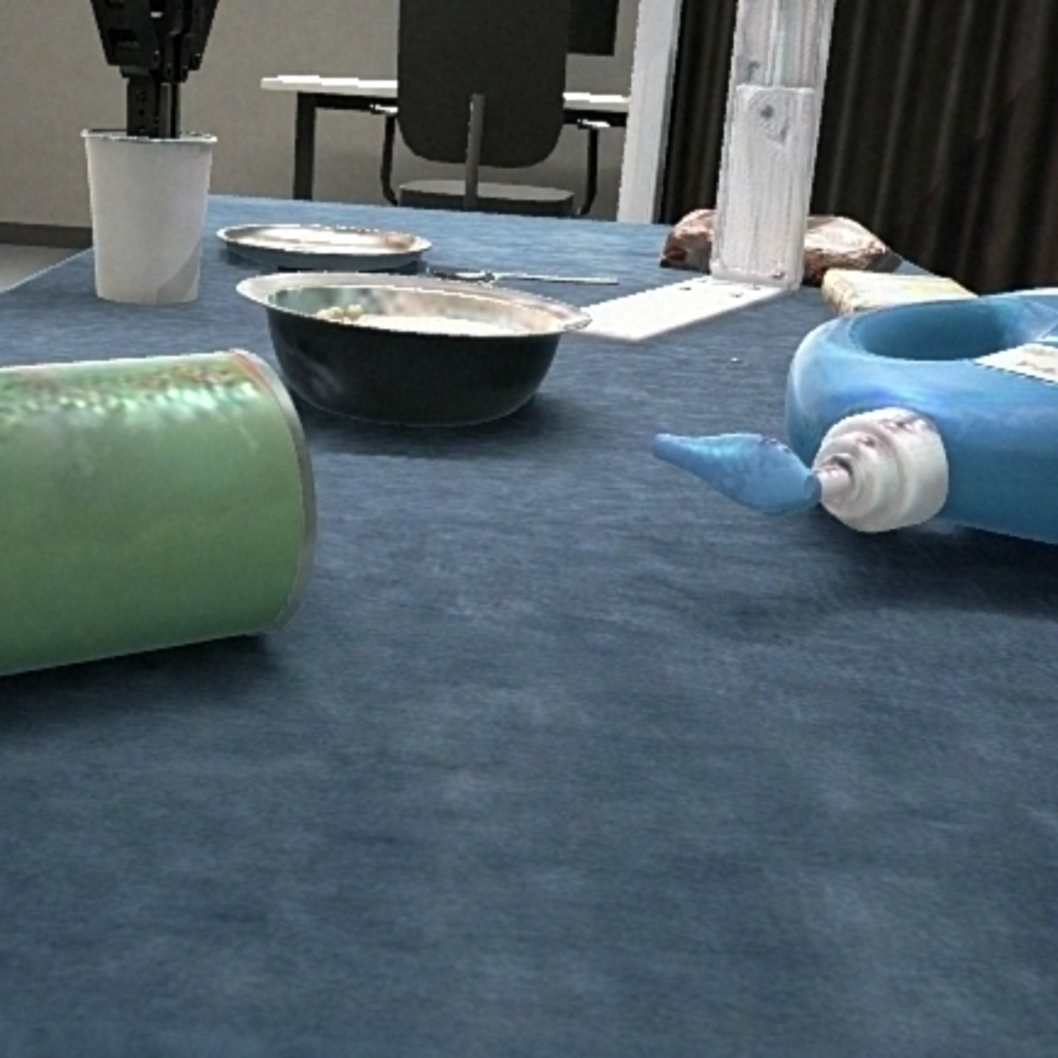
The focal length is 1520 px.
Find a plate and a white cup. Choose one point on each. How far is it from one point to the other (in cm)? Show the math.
Plate: at (354, 244), depth ≈ 104.2 cm
White cup: at (166, 235), depth ≈ 77.8 cm
Difference in the image plane ≈ 9.1 cm
Depth difference = 104.2 − 77.8 = 26.4 cm
Total distance = √(difference in the image plane² + depth difference²) = √(9.1² + 26.4²) = 27.9 cm
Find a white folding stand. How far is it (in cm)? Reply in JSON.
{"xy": [778, 67], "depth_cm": 93.9}
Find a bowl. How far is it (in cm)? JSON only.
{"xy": [303, 340], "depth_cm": 55.4}
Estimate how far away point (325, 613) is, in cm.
37.6
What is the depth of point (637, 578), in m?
0.42
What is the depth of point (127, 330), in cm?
71.6
